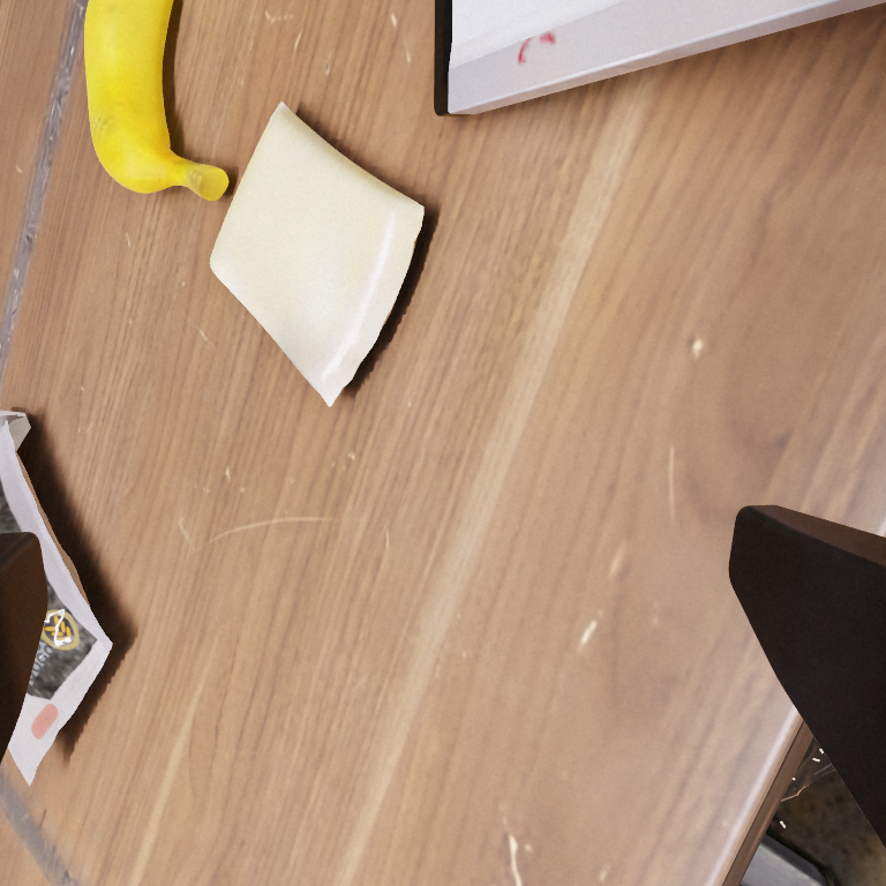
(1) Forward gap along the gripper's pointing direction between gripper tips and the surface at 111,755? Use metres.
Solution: It's 0.268 m.
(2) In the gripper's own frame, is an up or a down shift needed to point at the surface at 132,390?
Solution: It's down.
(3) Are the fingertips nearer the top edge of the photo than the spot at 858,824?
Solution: Yep.
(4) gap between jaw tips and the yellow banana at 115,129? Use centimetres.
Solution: Something like 35.6 cm.
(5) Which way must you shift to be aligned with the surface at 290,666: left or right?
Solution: Pretty sure it's left.
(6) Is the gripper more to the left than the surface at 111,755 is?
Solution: nope
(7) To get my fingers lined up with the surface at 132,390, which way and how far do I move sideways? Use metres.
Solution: 0.098 m left, approximately.
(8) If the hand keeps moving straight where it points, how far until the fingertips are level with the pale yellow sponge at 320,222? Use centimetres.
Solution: Roughly 24.6 cm.
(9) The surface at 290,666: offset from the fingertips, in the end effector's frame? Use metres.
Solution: You'd move 0.019 m left, 0.161 m down and 0.210 m forward.
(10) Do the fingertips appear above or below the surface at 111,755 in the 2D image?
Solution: The fingertips appear above the surface at 111,755 in the 2D image.
